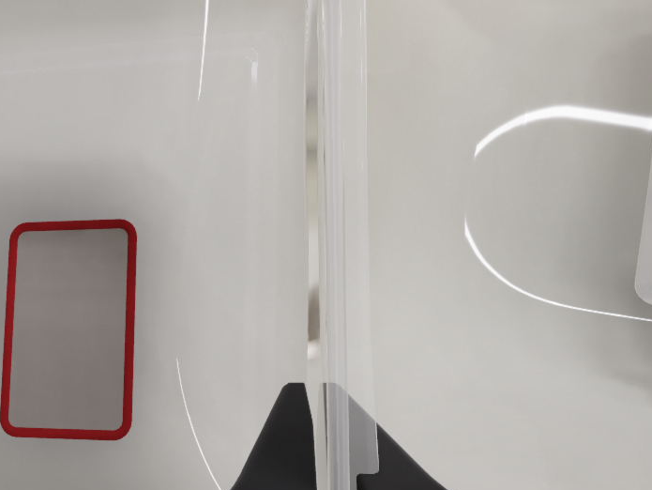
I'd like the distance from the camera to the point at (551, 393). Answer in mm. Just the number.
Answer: 213
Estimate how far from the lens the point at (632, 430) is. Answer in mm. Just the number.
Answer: 202
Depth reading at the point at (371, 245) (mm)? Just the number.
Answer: 219
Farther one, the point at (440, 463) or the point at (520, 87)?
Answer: point at (520, 87)
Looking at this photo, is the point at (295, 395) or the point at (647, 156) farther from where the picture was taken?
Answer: point at (647, 156)
